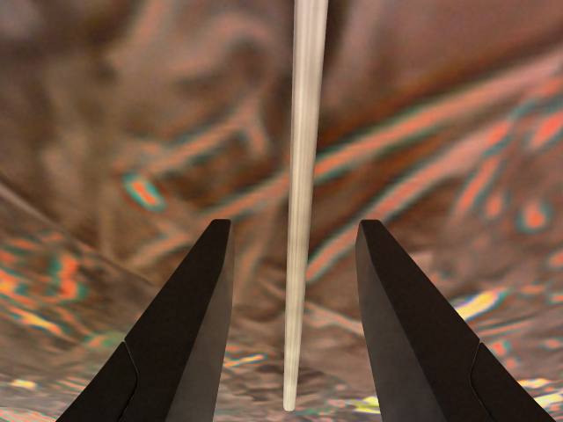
The distance from the camera to pixel <338, 325> exceeds that to pixel <368, 109> by six centimetres.
Measured point to point, pixel <361, 251> and pixel <368, 109> are three centimetres apart.
Checking pixel <88, 251> against the thin wooden stick at <308, 84>, the one with less depth is the thin wooden stick at <308, 84>.
The camera's distance to pixel <421, 249> comes out to eleven centimetres.
